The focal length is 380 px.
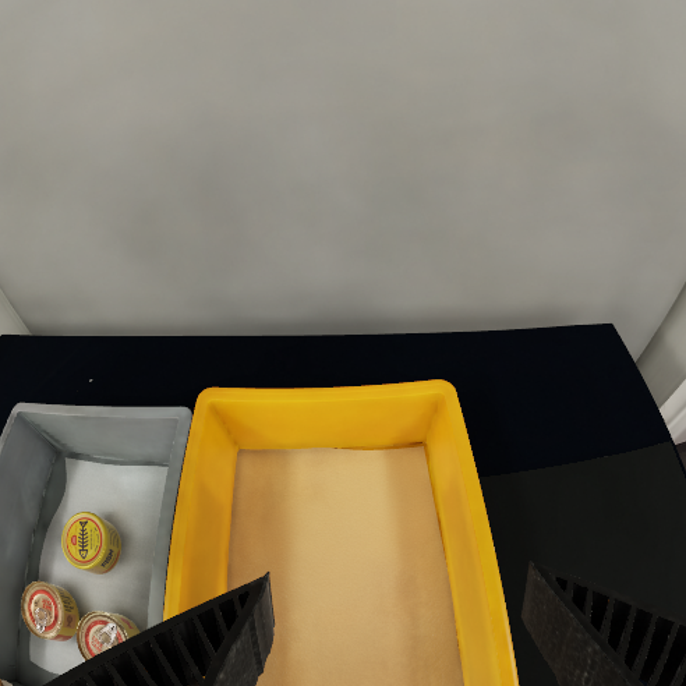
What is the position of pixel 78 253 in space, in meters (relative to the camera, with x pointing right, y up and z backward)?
(-0.483, 0.152, -0.558)

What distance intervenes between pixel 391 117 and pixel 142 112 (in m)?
0.336

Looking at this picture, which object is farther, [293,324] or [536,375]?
[293,324]

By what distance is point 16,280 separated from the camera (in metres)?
0.596

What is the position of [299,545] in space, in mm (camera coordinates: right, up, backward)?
(-51, -223, -374)

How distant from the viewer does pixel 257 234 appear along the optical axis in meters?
0.550

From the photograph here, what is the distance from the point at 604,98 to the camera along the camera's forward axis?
36.0 cm

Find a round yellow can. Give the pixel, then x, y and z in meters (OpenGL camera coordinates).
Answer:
(99, 545), at (-0.282, -0.237, -0.332)

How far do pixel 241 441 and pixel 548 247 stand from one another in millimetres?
561

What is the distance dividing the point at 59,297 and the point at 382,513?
73.6 centimetres

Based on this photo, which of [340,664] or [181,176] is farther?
[181,176]

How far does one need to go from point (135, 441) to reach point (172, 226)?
12.84 inches

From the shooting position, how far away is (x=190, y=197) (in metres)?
0.497

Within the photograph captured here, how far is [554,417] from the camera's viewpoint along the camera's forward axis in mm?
464

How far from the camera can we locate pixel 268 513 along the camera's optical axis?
400mm

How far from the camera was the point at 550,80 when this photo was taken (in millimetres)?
357

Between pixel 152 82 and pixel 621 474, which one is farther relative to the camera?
pixel 621 474

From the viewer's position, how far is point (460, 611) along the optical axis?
29.2cm
